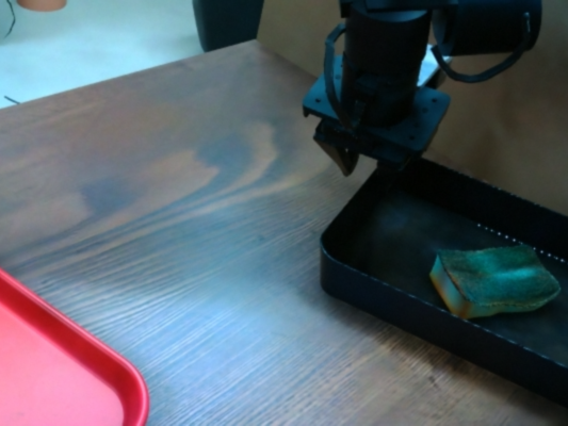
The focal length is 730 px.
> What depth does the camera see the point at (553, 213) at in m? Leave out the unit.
0.647
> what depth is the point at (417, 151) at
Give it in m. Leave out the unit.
0.543
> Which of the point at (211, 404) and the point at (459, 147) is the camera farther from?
point at (459, 147)
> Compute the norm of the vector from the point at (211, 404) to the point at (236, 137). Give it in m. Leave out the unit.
0.328
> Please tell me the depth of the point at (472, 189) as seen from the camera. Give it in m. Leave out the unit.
0.672
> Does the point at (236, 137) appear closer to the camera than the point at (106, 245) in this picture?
no
